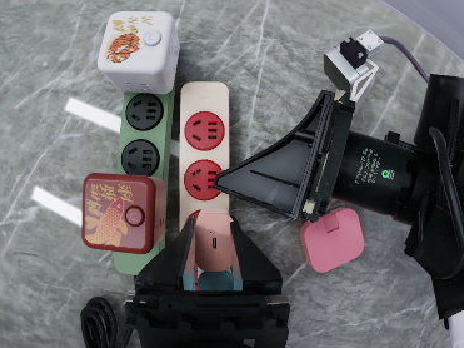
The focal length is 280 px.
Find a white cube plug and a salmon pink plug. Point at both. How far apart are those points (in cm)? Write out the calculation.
White cube plug: at (123, 59), depth: about 19.6 cm
Salmon pink plug: at (210, 250), depth: about 19.3 cm
Offset across the image: about 15.6 cm
Depth offset = 19.6 - 19.3 = 0.3 cm
Distance = sqrt(offset across the image^2 + depth offset^2) = sqrt(15.6^2 + 0.3^2) = 15.6 cm
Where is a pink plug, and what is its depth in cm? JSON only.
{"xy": [340, 237], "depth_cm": 26.6}
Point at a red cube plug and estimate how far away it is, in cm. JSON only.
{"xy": [135, 208], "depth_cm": 18.8}
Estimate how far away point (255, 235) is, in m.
0.281
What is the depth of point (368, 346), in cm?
27.5
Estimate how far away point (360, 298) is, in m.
0.279
